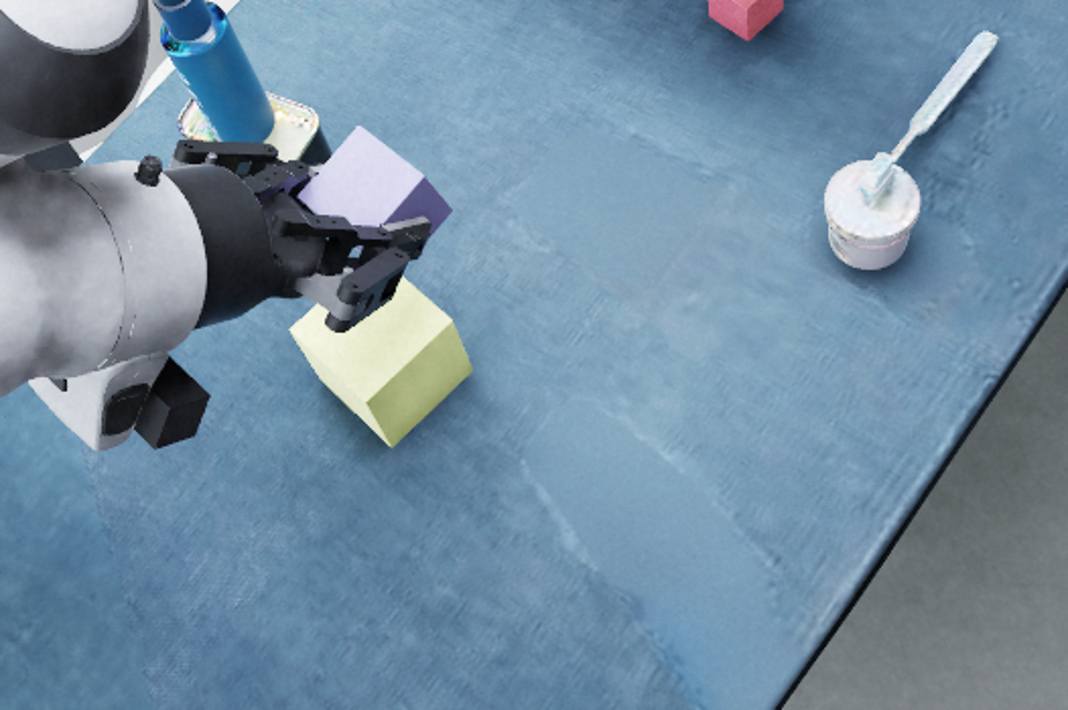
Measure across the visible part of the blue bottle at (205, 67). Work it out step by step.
Physical size ≈ 3.9 cm
Edge pixels: (183, 79), (243, 49)
Size in the image = √((243 − 183)² + (79 − 49)²) = 67 px
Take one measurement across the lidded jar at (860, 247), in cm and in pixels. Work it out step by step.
Physical size ≈ 4.2 cm
Edge pixels: (830, 245), (903, 250)
Size in the image = √((903 − 830)² + (250 − 245)²) = 73 px
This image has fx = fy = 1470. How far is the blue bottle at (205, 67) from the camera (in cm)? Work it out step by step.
Depth = focal length × physical size ÷ size in the image = 1470 × 3.9 ÷ 67 = 85.6 cm
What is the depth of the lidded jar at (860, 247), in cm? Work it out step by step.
Depth = focal length × physical size ÷ size in the image = 1470 × 4.2 ÷ 73 = 84.6 cm
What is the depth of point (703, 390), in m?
0.871
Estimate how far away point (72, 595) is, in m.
0.889
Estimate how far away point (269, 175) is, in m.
0.734
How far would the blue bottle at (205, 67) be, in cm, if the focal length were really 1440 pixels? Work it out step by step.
Depth = focal length × physical size ÷ size in the image = 1440 × 3.9 ÷ 67 = 83.8 cm
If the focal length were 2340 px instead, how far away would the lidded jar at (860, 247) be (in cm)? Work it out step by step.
Depth = focal length × physical size ÷ size in the image = 2340 × 4.2 ÷ 73 = 134.6 cm
